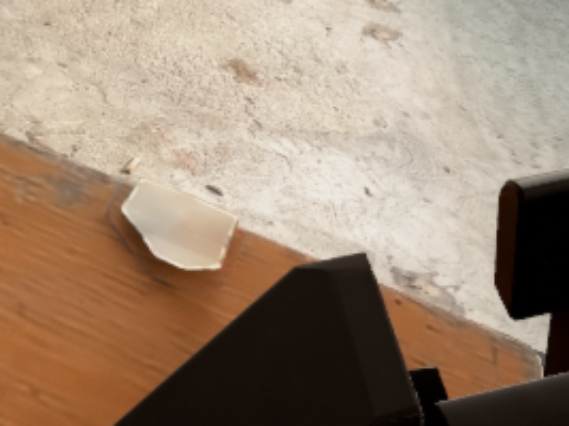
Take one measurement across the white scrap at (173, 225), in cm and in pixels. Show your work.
Actual size ≈ 2.4 cm
Edges: (121, 205), (227, 247)
Apparent size = √((227 - 121)² + (247 - 205)²) = 114 px
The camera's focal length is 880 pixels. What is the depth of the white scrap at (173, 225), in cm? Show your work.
Distance = focal length × actual size / apparent size = 880 × 2.4 / 114 = 18.5 cm
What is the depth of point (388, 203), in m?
1.50
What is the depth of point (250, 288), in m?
0.19
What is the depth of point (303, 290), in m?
0.08
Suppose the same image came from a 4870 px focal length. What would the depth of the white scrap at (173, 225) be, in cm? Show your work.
Distance = focal length × actual size / apparent size = 4870 × 2.4 / 114 = 102.5 cm
